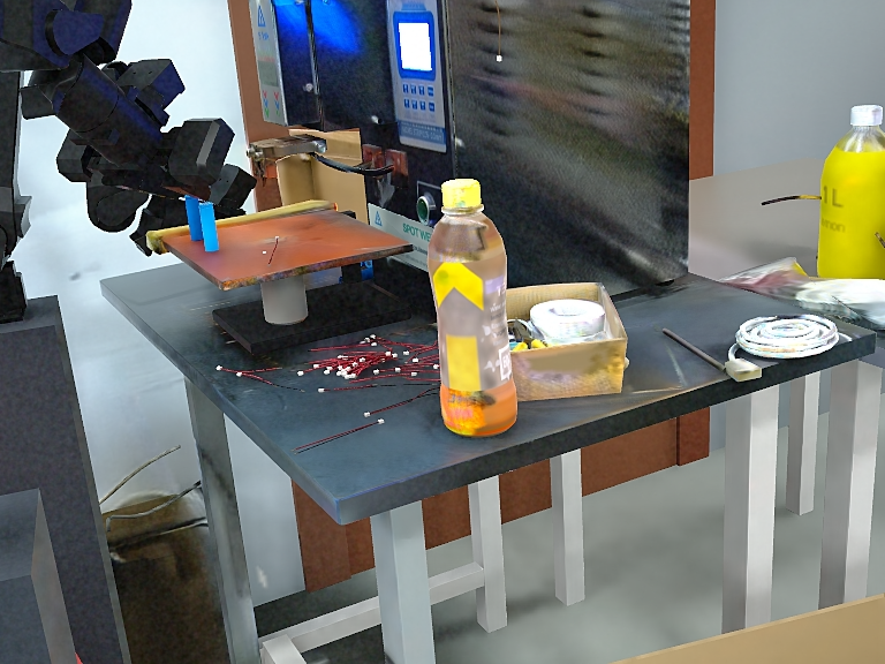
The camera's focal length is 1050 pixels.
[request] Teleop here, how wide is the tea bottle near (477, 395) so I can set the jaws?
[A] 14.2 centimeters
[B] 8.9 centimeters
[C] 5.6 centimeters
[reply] C
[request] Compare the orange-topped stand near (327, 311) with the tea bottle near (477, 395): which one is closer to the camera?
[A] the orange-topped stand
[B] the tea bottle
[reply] B
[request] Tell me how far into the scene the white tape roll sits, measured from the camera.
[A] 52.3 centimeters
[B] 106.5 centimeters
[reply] B
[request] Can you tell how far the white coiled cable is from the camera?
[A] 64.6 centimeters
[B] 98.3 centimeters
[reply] B
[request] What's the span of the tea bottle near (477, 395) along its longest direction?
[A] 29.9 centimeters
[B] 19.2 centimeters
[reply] B
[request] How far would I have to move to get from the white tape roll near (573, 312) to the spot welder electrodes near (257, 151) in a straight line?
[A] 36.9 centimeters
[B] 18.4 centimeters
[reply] A
